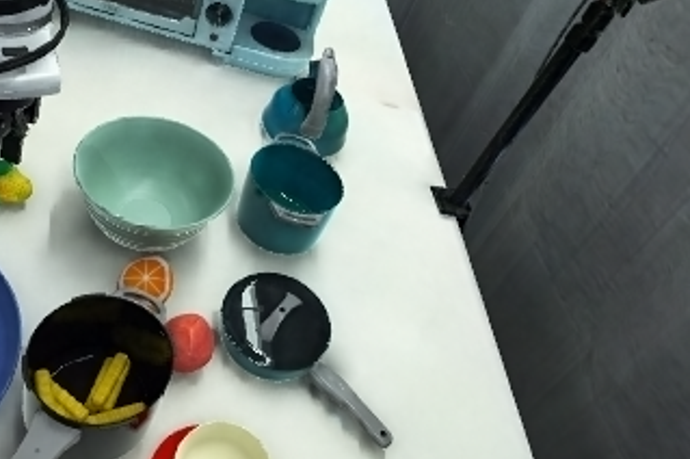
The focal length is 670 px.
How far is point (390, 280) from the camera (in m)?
0.797
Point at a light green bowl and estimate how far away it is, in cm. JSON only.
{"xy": [191, 178], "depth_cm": 77.0}
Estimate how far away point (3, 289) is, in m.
0.602
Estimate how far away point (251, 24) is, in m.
1.068
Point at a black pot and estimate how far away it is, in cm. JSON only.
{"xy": [70, 353], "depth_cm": 60.0}
